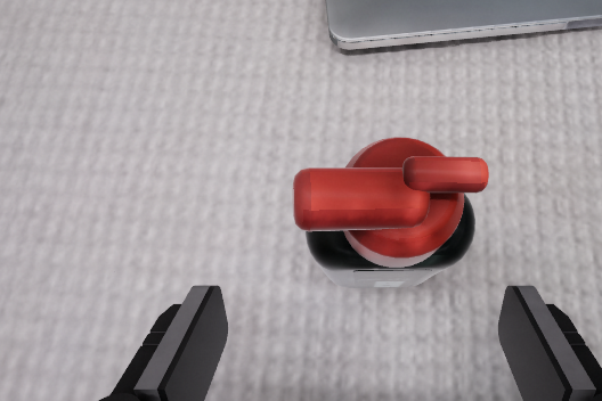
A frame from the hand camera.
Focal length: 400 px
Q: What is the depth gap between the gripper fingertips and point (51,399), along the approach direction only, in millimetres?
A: 12 mm
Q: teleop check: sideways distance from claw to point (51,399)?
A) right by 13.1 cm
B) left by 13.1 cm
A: B
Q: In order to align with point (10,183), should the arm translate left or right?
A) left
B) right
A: A
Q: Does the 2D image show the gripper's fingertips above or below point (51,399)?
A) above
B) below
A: A
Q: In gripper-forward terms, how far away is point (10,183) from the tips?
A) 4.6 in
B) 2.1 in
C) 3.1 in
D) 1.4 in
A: C
